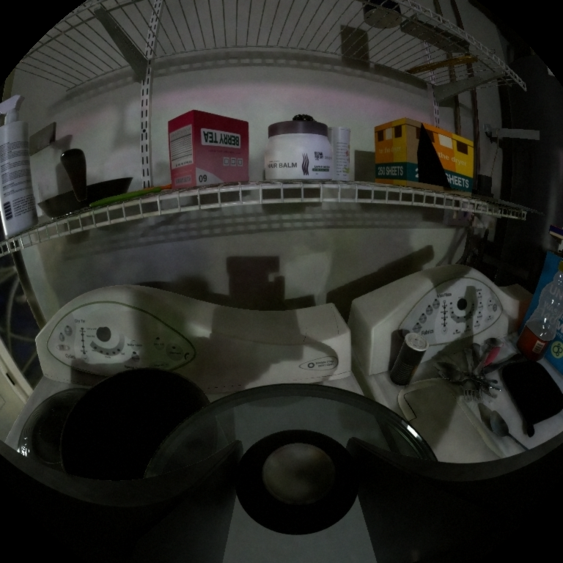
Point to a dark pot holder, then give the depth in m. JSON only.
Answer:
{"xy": [520, 383], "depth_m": 0.262}

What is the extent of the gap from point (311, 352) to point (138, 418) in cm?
29.4

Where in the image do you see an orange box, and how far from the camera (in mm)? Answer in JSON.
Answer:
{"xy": [451, 169], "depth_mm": 335}

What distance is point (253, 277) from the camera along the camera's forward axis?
2.194 feet

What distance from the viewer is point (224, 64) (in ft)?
1.33

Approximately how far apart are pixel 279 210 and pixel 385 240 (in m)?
0.35

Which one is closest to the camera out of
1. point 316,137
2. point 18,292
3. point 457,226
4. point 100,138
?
point 316,137

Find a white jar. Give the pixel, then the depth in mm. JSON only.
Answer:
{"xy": [282, 152], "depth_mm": 281}

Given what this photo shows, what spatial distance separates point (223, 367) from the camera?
0.35m

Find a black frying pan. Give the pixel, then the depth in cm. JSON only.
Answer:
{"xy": [77, 163], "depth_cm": 16.2}

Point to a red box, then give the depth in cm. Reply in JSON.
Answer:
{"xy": [191, 156], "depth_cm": 30.6}

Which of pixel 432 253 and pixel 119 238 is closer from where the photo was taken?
pixel 119 238

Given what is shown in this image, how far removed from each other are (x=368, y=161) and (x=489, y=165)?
64.6 cm

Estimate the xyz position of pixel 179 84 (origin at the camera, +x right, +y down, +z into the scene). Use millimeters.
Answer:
(-257, -499, 411)

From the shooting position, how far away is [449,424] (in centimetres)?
24.9

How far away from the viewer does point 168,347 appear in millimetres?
344

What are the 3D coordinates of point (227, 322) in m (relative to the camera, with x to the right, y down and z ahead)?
(-0.091, 0.070, 0.386)

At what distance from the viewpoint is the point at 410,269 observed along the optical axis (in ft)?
2.48

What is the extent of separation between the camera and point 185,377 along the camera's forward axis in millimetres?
239

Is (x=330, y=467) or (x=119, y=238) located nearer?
(x=330, y=467)

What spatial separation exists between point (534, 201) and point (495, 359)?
0.63m

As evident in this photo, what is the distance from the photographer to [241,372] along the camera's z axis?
0.36 m
